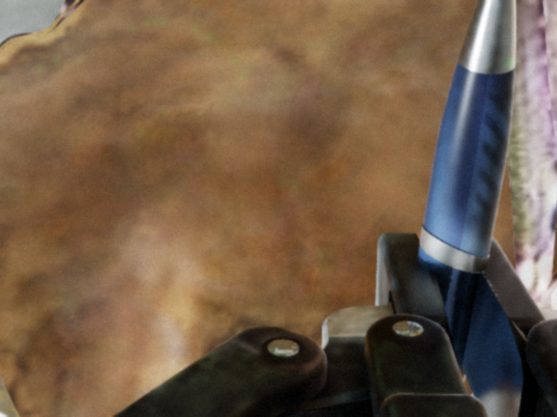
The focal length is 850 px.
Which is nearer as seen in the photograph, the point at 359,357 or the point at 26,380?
the point at 359,357

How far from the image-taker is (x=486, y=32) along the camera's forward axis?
12.2 cm

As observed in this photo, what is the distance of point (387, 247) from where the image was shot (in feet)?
0.51

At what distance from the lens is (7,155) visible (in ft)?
0.55

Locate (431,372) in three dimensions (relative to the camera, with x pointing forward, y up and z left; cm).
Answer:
(11.1, -2.1, -2.0)

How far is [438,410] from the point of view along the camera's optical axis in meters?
0.10

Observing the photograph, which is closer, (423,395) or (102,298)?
(423,395)

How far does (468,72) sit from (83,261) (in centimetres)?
10.5

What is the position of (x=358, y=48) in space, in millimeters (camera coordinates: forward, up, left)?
(181, 34, -17)

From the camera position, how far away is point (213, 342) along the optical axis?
20.2cm

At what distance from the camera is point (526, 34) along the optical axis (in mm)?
171

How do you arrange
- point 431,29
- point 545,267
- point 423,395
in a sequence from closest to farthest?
point 423,395, point 431,29, point 545,267

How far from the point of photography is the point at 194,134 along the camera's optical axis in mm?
187

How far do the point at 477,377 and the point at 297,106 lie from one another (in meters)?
0.07

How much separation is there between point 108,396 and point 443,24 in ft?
0.38

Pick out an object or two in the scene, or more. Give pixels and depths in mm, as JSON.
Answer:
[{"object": "blue pen", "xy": [462, 120], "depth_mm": 130}]

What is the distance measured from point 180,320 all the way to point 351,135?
5.9 cm

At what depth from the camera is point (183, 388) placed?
0.11 meters
